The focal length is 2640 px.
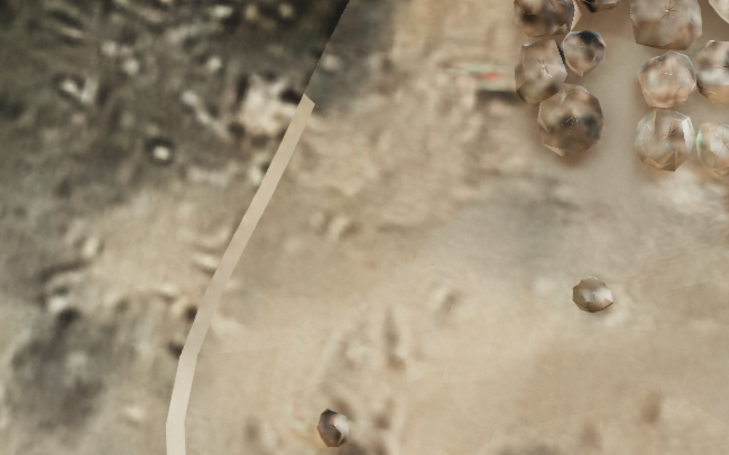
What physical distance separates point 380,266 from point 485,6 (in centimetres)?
4.6

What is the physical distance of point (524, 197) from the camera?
0.410 m

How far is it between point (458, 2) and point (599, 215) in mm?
42

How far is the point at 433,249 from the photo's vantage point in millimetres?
408

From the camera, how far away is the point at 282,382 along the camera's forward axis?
404 millimetres

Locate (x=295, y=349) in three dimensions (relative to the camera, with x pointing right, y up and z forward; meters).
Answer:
(-0.011, -0.019, 0.406)

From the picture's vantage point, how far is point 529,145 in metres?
0.413

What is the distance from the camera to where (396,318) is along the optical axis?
1.331 feet

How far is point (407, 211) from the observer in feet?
1.347

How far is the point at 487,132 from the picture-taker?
1.357 feet

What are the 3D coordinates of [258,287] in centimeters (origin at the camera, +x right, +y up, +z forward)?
(-1.6, -0.9, 40.9)

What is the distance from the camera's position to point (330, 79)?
41.7cm

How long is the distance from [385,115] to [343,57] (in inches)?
0.46

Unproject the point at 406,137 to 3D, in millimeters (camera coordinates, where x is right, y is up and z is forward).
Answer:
(7, 14, 414)

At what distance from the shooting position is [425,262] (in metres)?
0.408

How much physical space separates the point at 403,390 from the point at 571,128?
0.049 metres

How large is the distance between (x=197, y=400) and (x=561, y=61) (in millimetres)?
78
